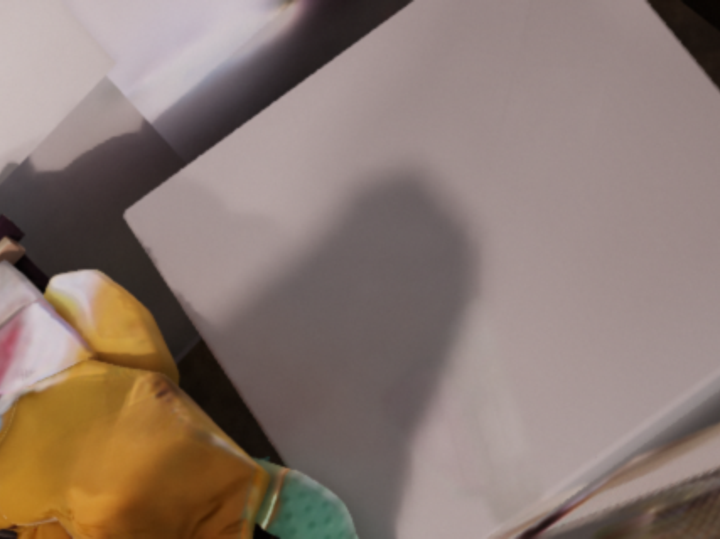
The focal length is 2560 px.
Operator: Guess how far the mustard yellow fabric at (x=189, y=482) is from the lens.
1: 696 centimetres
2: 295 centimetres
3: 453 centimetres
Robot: 2
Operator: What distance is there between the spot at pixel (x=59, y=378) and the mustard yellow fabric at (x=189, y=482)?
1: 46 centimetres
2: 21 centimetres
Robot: 2
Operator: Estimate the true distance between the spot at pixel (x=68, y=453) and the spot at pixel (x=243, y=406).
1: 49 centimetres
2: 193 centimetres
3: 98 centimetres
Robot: 3
